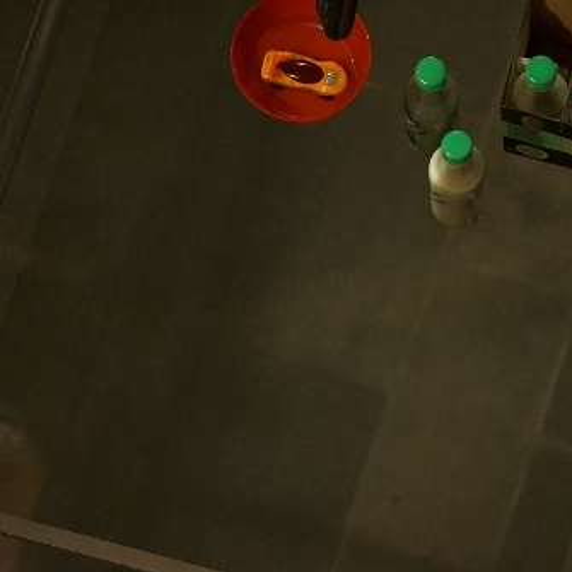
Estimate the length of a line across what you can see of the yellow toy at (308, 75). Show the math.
True size ≈ 7.2 cm
Endpoints: (263, 66), (346, 83)
Size in pixels = √((346 - 263)² + (83 - 66)²) = 85 px
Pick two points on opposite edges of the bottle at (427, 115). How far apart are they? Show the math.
True size ≈ 4.5 cm
Endpoints: (406, 116), (460, 114)
Size in pixels = √((460 - 406)² + (116 - 114)²) = 54 px
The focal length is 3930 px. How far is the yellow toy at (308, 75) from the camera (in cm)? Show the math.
Depth = focal length · true size / size in pixels = 3930 · 7.2 / 85 = 332.9 cm
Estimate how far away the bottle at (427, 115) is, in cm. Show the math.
Depth = focal length · true size / size in pixels = 3930 · 4.5 / 54 = 327.5 cm
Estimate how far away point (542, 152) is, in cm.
333.5
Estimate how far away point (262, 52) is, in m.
3.377
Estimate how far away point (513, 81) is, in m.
3.307
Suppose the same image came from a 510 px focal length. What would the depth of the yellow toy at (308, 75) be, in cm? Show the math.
Depth = focal length · true size / size in pixels = 510 · 7.2 / 85 = 43.2 cm
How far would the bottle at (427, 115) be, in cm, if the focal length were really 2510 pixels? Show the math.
Depth = focal length · true size / size in pixels = 2510 · 4.5 / 54 = 209.2 cm
